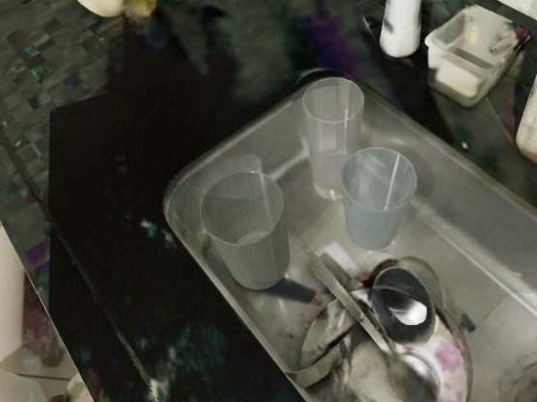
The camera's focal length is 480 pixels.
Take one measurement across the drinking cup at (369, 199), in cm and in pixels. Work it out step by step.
Actual span ≈ 7.7 cm
Opposite edges: (342, 199), (411, 199)
Apparent span = 411 - 342 = 69 px
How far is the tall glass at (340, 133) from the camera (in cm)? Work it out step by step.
Actual span ≈ 6.7 cm
Opposite edges: (306, 133), (360, 133)
Apparent span = 360 - 306 = 54 px
Depth = focal length · actual span / apparent span = 480 · 6.7 / 54 = 59.6 cm
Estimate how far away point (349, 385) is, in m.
0.537
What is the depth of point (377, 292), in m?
0.577
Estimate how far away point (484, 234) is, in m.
0.574
